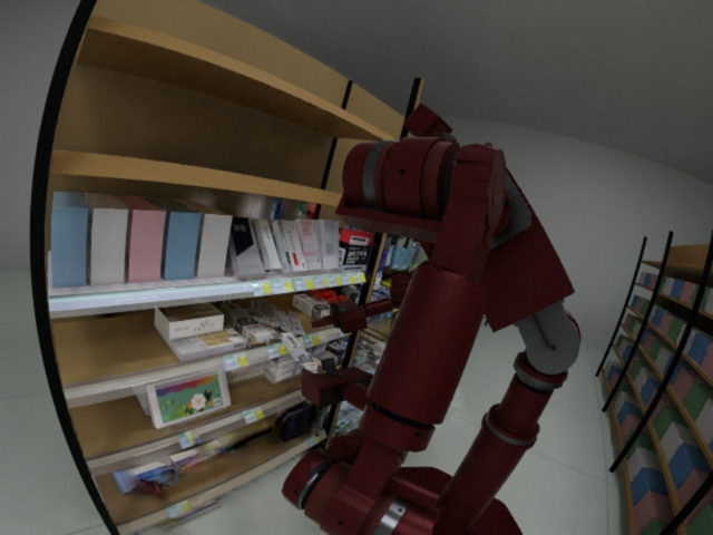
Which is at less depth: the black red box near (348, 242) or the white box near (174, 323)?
white box
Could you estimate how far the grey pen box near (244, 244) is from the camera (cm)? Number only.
78.2
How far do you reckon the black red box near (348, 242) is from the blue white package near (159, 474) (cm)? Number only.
102.3
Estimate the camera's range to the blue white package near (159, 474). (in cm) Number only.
76.6
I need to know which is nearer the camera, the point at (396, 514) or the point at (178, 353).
point at (396, 514)
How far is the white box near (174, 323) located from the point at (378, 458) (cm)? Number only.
68.2
